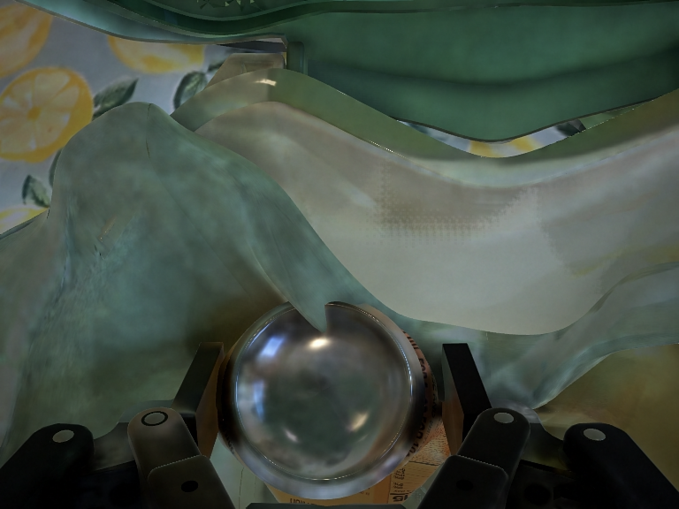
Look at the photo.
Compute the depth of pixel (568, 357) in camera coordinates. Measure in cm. It's about 17.8 centimetres away.
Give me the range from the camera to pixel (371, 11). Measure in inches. Maybe 6.3 inches.
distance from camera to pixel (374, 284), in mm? Approximately 289 millimetres.
